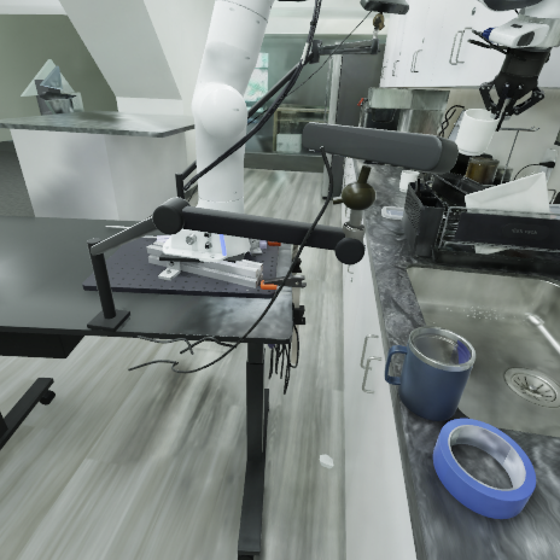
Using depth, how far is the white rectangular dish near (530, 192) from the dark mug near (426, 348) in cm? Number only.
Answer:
59.9
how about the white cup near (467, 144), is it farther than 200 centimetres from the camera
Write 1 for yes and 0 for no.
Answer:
0
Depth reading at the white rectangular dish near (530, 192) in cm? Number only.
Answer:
86.2
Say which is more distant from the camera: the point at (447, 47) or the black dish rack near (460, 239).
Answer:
point at (447, 47)
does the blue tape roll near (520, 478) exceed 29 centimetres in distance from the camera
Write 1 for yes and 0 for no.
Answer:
1
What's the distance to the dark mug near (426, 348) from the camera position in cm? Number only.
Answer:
55.9
